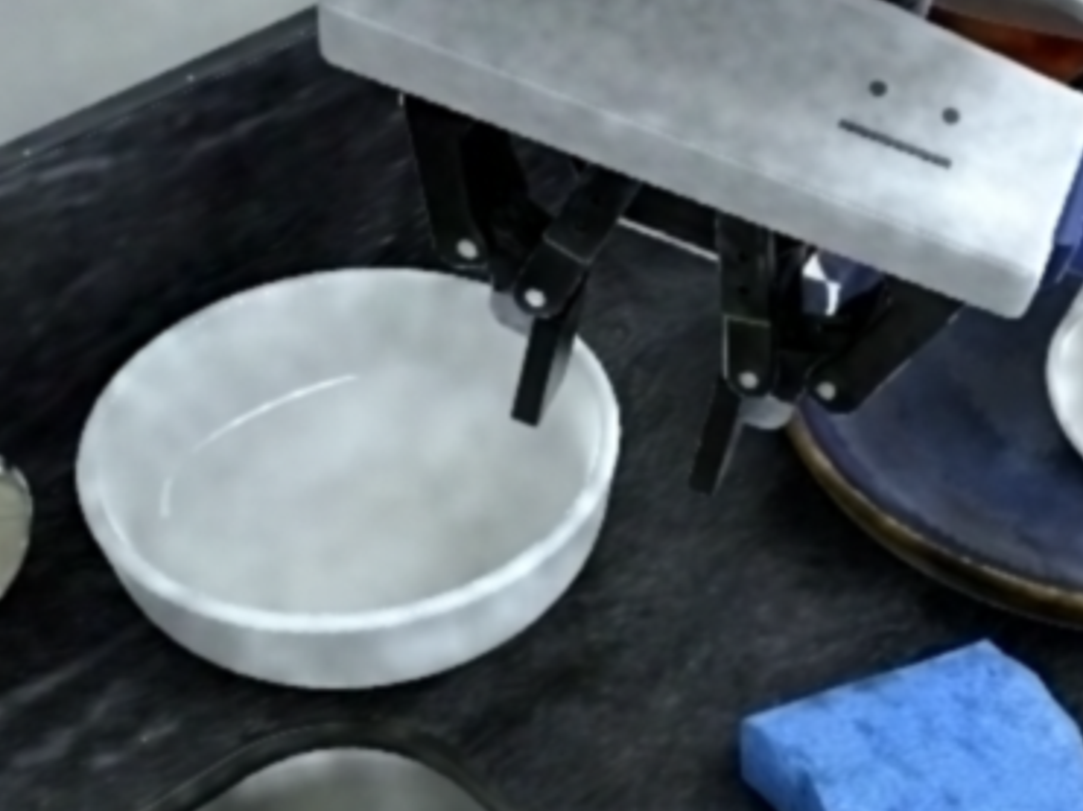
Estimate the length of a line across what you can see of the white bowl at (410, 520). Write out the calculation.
True size ≈ 13.5 cm
Opposite edges: (76, 478), (613, 478)
Size in pixels = 613 - 76 = 537 px
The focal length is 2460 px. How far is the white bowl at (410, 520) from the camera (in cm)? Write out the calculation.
Distance = focal length * true size / size in pixels = 2460 * 13.5 / 537 = 61.8 cm
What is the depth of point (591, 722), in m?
0.637
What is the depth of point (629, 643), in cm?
65.7
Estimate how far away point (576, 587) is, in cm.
67.1
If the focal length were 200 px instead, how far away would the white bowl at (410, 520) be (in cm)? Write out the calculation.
Distance = focal length * true size / size in pixels = 200 * 13.5 / 537 = 5.0 cm
